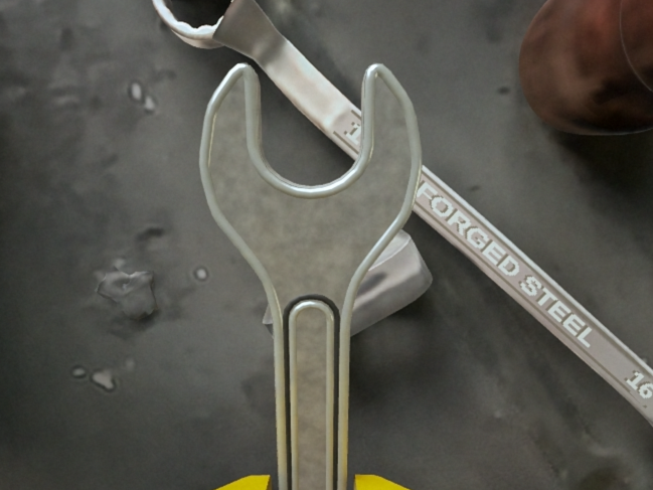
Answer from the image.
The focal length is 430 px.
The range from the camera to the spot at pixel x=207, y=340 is 0.16 m.
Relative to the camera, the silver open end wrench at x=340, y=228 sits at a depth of 0.07 m.
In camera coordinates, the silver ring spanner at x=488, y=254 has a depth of 0.14 m.
